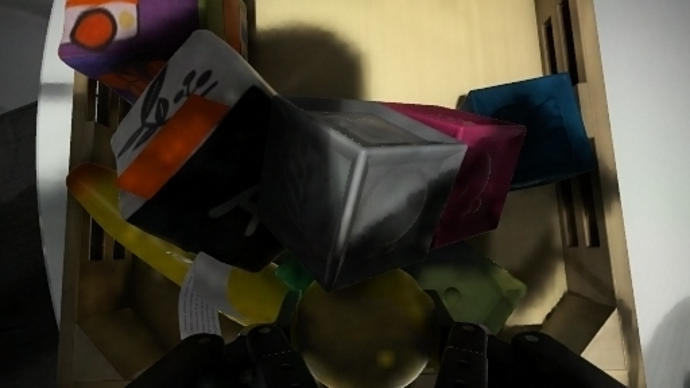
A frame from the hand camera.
The approach depth from the fingertips to the magenta block at (x=476, y=202) is about five millimetres.
Lining my fingers up with the magenta block at (x=476, y=202) takes a sideways move of fifty-three millimetres right.
In the end effector's frame, the magenta block at (x=476, y=202)'s up/down displacement from the approach line is forty-nine millimetres up.
